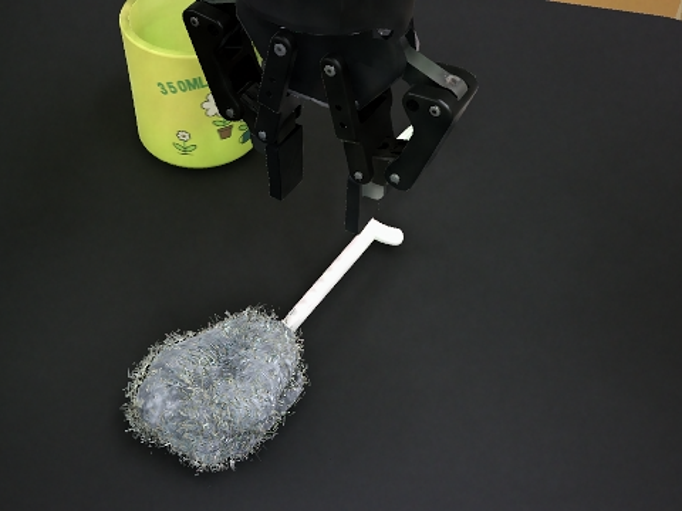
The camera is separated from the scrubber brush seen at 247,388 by 47.4 cm.
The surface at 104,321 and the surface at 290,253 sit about 11.9 cm from each other.
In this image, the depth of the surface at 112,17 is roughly 76.3 cm.
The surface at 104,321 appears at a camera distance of 56.0 cm.
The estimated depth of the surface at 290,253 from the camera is 60.2 cm.
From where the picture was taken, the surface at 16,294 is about 57.1 cm away.
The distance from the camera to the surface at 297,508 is 48.6 cm.
